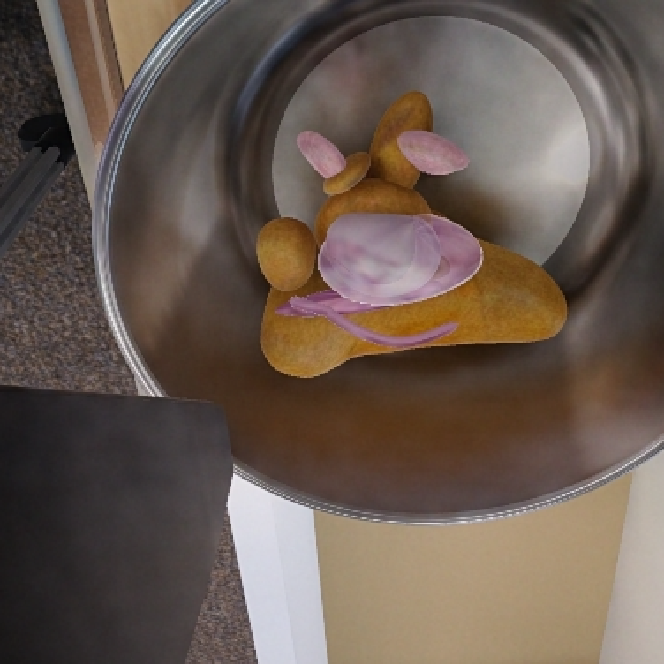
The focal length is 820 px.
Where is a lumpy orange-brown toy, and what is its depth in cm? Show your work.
Pixel: (389, 278)
Endpoints: (380, 120), (417, 347)
Size in the image = sqrt((417 - 380)^2 + (347 - 120)^2) = 230 px
Actual size ≈ 4.1 cm
Distance from the camera = focal length * actual size / size in the image = 820 * 4.1 / 230 = 14.6 cm
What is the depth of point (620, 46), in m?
0.15
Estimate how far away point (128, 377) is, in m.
0.87
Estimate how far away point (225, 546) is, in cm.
103.2
